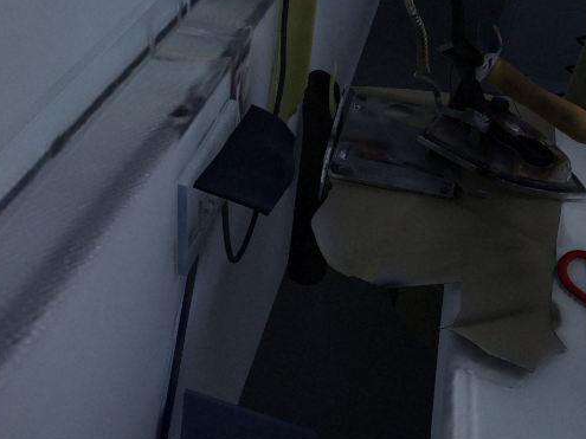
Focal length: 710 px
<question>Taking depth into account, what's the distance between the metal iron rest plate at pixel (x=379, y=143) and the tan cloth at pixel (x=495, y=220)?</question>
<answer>Approx. 19.4 centimeters</answer>
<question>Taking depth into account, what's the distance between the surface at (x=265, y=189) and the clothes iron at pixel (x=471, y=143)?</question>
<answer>Approx. 27.7 centimeters</answer>
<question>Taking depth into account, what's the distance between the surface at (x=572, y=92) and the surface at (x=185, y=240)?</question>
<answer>Approx. 80.1 centimeters</answer>
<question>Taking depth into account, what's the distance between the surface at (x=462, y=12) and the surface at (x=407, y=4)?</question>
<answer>Approx. 7.7 centimeters</answer>
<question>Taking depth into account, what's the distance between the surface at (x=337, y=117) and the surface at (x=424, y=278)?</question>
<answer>Approx. 31.5 centimeters</answer>
